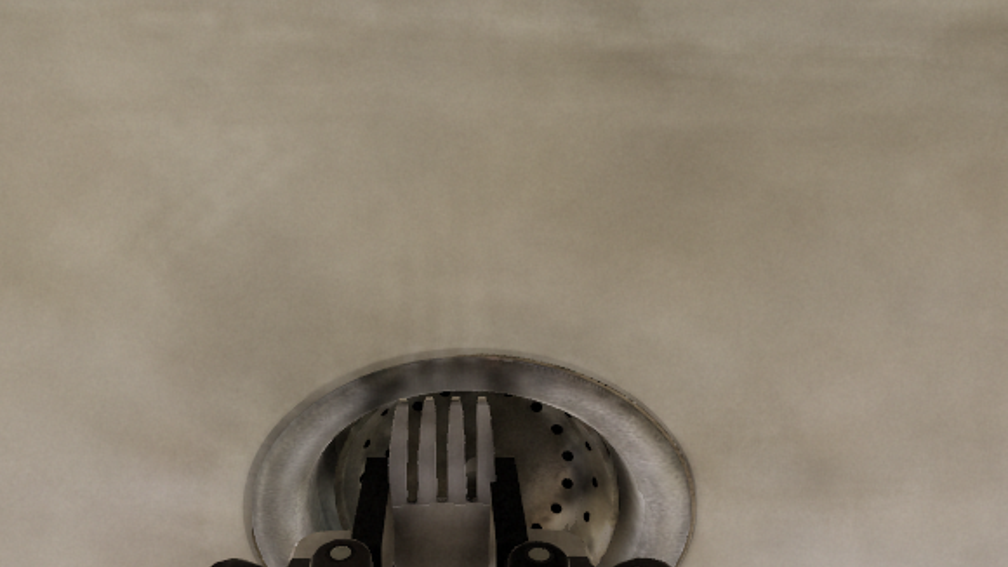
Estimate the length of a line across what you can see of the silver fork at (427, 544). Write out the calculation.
Actual size ≈ 2.3 cm
Opposite edges: (394, 544), (488, 544)
Apparent size = 488 - 394 = 94 px
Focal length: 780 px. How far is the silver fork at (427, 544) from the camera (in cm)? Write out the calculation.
Depth = focal length × actual size / apparent size = 780 × 2.3 / 94 = 19.1 cm
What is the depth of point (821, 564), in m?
0.207
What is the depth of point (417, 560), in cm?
19.1
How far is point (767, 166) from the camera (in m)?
0.144
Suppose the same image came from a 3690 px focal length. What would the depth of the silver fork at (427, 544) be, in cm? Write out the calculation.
Depth = focal length × actual size / apparent size = 3690 × 2.3 / 94 = 90.3 cm
